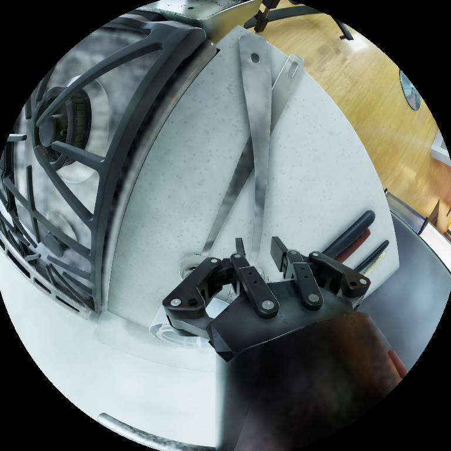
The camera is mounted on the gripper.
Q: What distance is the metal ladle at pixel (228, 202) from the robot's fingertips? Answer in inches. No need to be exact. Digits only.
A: 2
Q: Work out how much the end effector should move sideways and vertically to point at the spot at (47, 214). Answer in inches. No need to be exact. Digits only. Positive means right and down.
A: (-16, -1)
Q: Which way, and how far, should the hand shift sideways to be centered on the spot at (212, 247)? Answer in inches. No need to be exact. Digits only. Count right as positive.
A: -2
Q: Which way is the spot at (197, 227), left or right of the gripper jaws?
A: left
